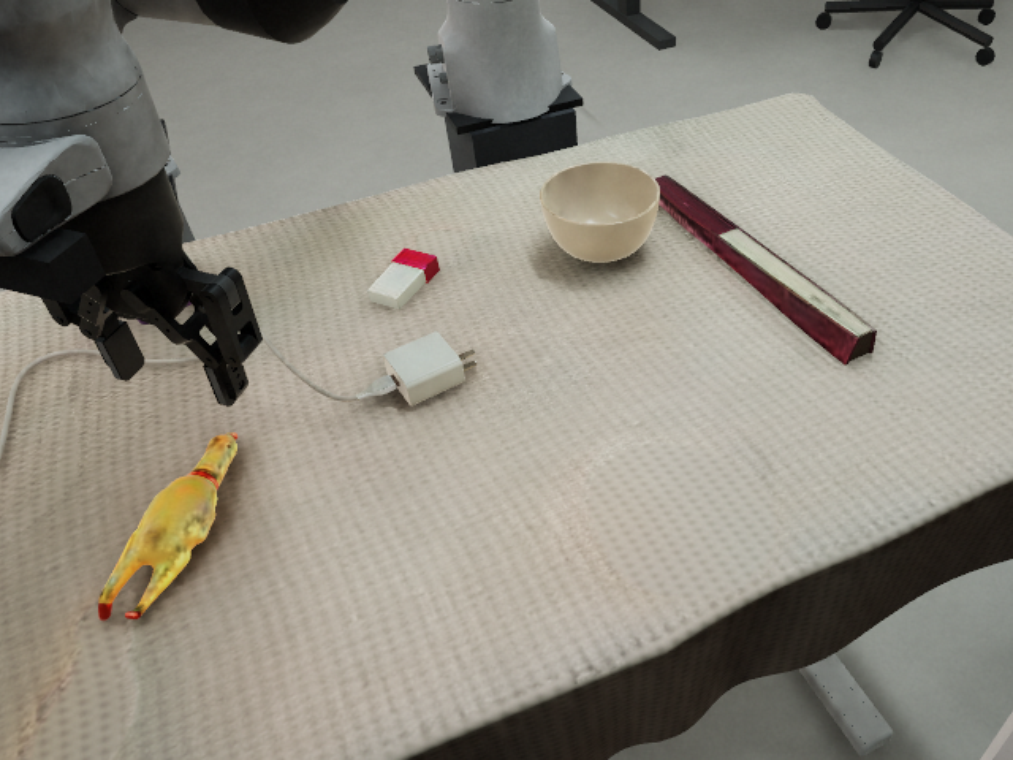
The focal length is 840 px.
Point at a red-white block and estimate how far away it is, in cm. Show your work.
Position in the image: (401, 287)
Edges: (379, 303), (413, 267)
Size in the image = √((413 - 379)² + (303 - 267)²) = 50 px
Real size ≈ 4.9 cm
Distance = focal length · real size / size in the image = 840 · 4.9 / 50 = 82.3 cm
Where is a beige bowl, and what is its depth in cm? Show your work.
Position in the image: (581, 225)
Edges: (543, 212), (656, 212)
Size in the image = 656 - 543 = 113 px
Real size ≈ 10.7 cm
Distance = focal length · real size / size in the image = 840 · 10.7 / 113 = 79.5 cm
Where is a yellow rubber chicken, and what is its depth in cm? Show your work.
Position in the image: (184, 515)
Edges: (145, 513), (197, 544)
Size in the image = √((197 - 145)² + (544 - 513)²) = 61 px
Real size ≈ 4.0 cm
Distance = focal length · real size / size in the image = 840 · 4.0 / 61 = 55.1 cm
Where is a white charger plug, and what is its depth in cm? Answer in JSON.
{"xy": [431, 368], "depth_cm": 69.0}
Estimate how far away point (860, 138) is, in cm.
100.0
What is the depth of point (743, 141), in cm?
100.3
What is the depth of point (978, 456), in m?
0.640
